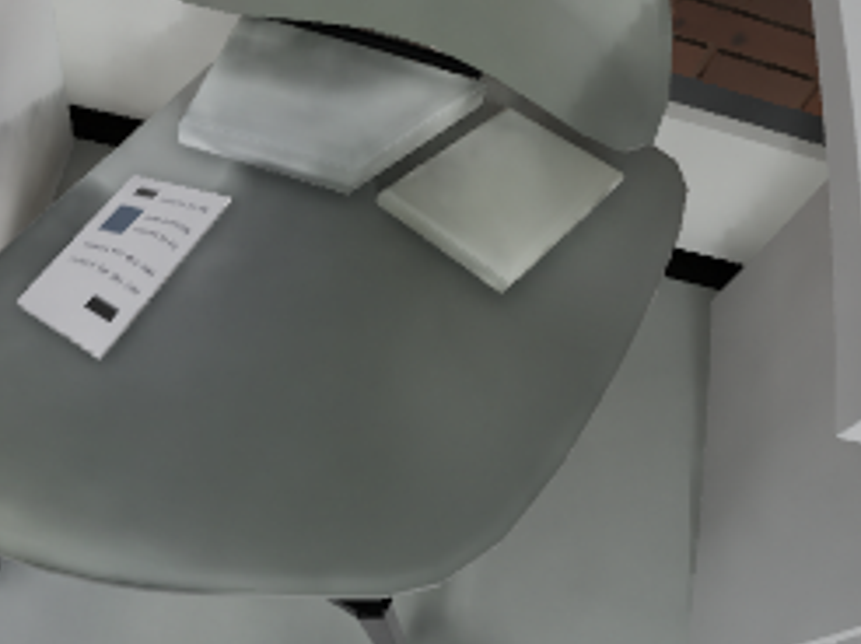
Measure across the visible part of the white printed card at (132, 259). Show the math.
Physical size ≈ 7.2 cm
Endpoints: (90, 224), (161, 283)
Size in the image = √((161 − 90)² + (283 − 224)²) = 92 px
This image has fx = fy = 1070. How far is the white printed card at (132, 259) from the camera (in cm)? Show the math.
Distance from the camera = focal length × physical size / size in the image = 1070 × 7.2 / 92 = 83.7 cm
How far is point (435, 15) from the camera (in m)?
0.786
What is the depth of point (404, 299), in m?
0.797
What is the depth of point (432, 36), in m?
0.798
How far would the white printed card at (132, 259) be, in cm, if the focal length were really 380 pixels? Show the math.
Distance from the camera = focal length × physical size / size in the image = 380 × 7.2 / 92 = 29.7 cm
